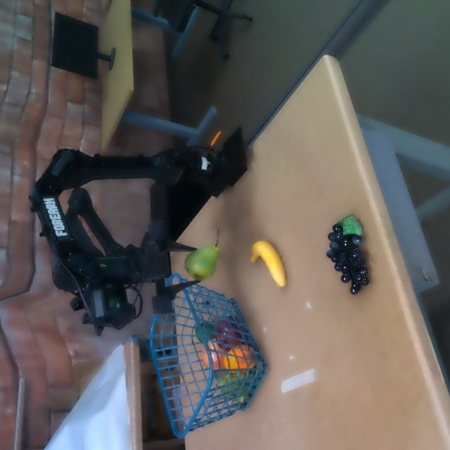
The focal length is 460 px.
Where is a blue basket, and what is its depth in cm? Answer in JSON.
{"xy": [211, 373], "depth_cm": 91.4}
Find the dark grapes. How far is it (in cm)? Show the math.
Pixel: (341, 236)
Edges: (335, 223), (366, 285)
Size in the image = √((366 − 335)² + (285 − 223)²) = 69 px
Real size ≈ 12.6 cm
Depth = focal length × real size ÷ size in the image = 460 × 12.6 ÷ 69 = 84.0 cm
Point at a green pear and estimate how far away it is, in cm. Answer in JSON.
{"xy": [203, 265], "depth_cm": 94.6}
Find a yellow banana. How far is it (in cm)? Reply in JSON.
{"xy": [261, 248], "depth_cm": 107.0}
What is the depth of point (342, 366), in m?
0.850
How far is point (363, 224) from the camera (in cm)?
84.9
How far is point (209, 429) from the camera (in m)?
1.252
